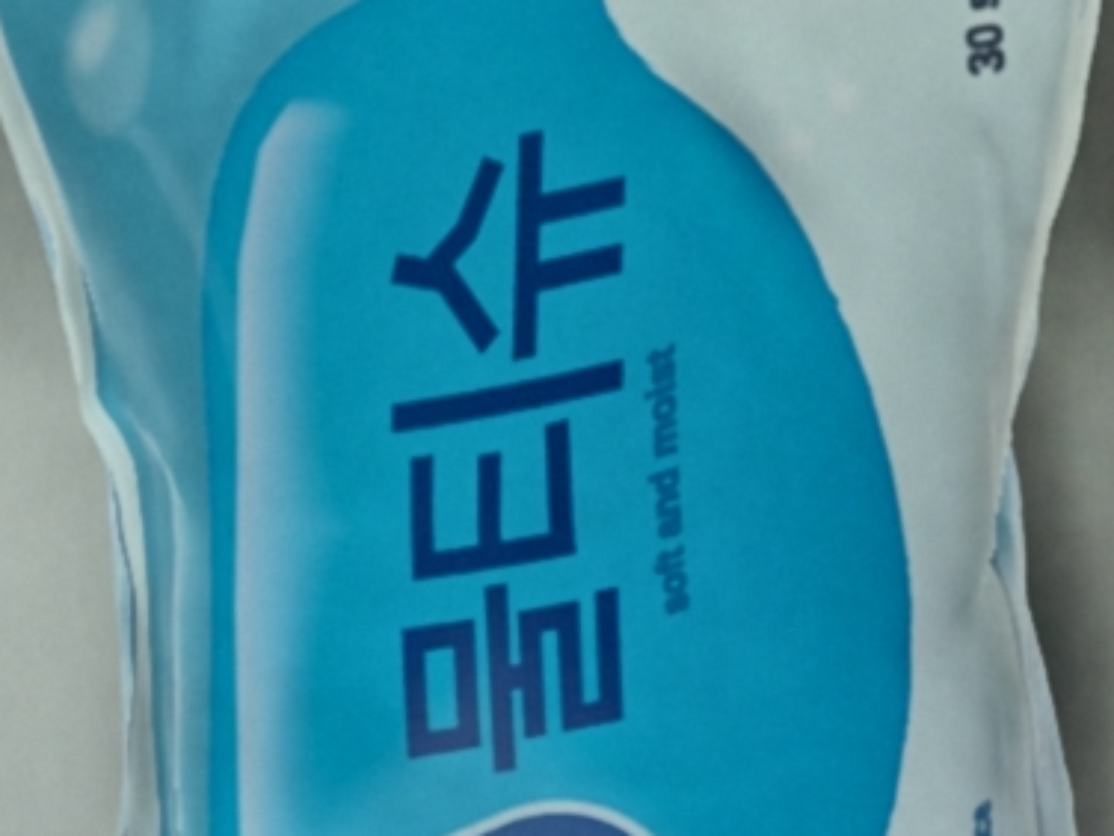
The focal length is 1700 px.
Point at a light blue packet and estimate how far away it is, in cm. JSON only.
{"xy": [472, 277], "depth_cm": 10.5}
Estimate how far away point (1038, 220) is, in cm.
11.2
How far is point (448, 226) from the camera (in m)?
0.105
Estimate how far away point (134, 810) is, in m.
0.122
